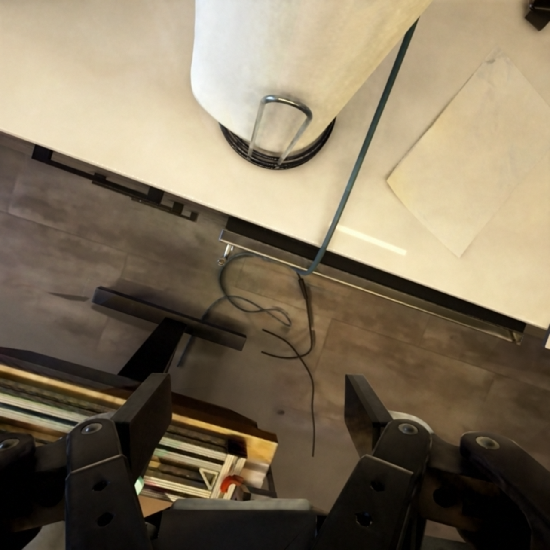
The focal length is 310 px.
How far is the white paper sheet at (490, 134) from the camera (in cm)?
48.4
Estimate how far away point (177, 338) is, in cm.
103.0
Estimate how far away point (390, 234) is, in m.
0.482
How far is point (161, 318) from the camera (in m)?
1.202
